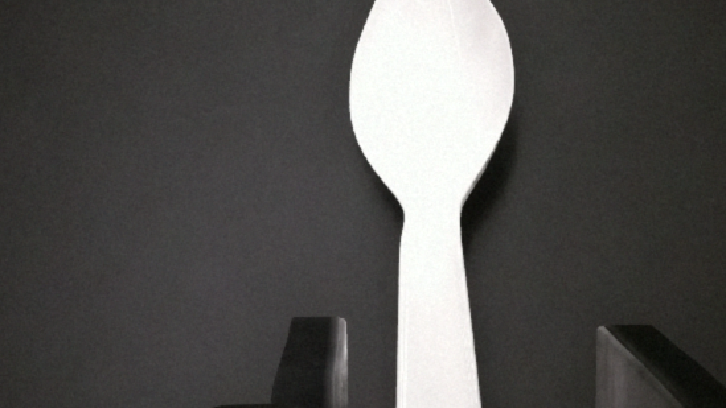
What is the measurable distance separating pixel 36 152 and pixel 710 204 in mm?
123

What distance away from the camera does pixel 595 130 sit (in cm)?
20.5

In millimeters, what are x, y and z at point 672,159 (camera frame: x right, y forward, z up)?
(57, 201, 8)

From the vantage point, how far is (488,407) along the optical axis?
17.4 centimetres

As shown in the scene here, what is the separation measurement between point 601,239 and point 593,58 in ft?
0.139

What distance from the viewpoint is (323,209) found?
0.641 feet

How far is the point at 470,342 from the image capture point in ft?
0.548

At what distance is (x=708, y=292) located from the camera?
0.186 m

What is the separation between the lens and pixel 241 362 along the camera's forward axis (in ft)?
0.585

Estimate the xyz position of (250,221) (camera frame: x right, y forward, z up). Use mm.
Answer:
(-20, 194, -3)

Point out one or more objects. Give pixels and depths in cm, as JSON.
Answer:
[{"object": "white utensil", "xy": [430, 126], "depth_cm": 20.4}]

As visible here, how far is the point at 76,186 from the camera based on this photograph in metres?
0.198

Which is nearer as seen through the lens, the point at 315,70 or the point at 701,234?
the point at 701,234

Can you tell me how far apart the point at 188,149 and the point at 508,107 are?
0.194ft

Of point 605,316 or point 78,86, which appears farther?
point 78,86

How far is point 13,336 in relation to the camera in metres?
0.181

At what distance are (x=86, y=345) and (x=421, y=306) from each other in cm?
5.5
